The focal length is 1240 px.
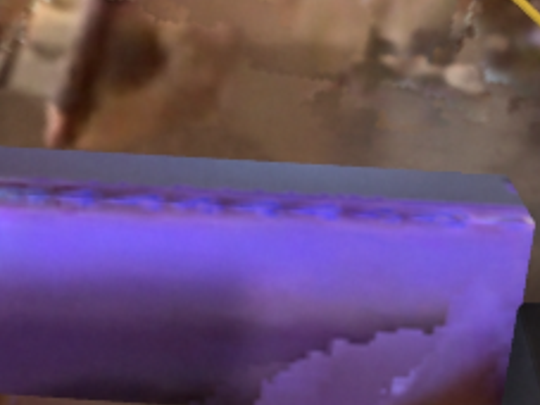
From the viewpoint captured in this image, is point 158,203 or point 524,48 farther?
point 524,48

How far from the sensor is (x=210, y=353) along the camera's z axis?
0.117 meters

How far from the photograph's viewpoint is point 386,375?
120mm

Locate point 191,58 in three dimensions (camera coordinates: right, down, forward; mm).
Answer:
(-13, -23, 199)

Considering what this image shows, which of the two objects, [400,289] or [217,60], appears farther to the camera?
[217,60]

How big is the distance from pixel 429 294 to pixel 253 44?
0.296 feet

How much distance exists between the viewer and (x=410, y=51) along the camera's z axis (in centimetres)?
20.1

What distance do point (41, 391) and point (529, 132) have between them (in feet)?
0.379

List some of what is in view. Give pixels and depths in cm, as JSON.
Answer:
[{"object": "purple rectangular block", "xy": [241, 318], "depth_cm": 11.6}]

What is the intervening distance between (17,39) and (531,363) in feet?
0.364

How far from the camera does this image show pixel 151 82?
200 mm

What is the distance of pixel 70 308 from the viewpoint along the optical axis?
0.114m

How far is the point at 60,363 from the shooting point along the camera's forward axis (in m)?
0.117

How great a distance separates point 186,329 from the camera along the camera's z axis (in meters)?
0.116

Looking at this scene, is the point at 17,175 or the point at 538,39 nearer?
the point at 17,175

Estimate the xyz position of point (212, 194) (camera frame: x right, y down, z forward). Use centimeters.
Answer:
(-0.5, -0.1, 11.2)

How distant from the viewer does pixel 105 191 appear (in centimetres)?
11.1
